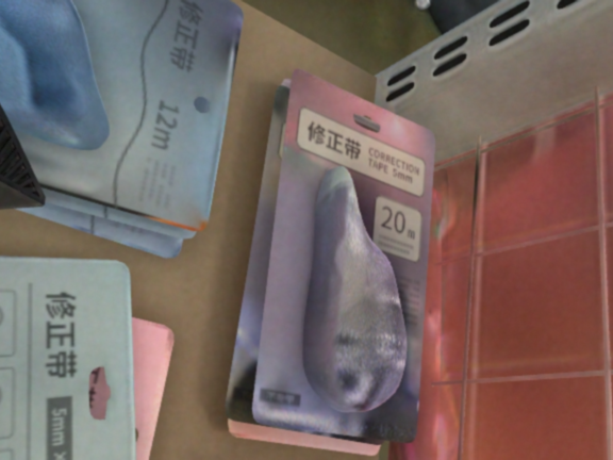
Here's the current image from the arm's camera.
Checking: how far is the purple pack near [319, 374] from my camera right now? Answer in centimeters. Roughly 22.6 centimeters
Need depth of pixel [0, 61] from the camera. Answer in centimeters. Roughly 17.8 centimeters
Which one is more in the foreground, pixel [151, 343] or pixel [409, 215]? Pixel [151, 343]
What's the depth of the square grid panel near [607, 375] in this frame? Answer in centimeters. Roughly 22.9 centimeters
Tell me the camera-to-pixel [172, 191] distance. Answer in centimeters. Roughly 21.9 centimeters
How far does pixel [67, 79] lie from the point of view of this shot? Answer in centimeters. Roughly 19.0 centimeters
